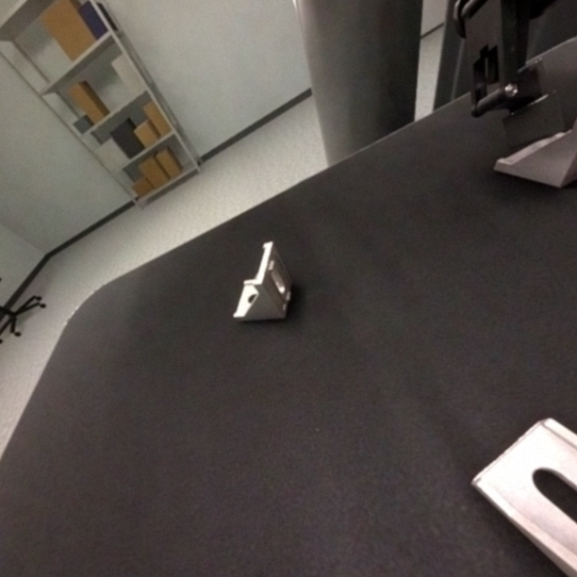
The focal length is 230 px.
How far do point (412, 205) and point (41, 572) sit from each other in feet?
1.09

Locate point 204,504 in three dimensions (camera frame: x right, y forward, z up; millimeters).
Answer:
(-44, 106, -110)

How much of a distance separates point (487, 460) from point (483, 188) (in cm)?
16.7

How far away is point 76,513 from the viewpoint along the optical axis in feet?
0.39

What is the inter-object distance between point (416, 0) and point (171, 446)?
0.58 meters

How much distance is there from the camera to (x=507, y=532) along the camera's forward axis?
0.264 ft

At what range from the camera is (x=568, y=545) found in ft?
0.24

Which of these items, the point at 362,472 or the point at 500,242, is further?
the point at 500,242

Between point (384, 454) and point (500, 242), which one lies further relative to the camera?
point (500, 242)

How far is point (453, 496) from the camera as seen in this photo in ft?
0.29

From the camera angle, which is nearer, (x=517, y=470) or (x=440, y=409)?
(x=517, y=470)

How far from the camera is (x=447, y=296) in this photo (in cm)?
13.9

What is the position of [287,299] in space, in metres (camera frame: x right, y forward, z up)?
(-0.004, 0.167, -0.009)

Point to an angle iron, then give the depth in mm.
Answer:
(272, 304), 150 mm

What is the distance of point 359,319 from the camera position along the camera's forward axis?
5.75 inches

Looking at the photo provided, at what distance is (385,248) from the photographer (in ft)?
0.57

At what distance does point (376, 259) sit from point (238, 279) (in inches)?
4.44

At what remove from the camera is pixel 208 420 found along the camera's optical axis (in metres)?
0.13
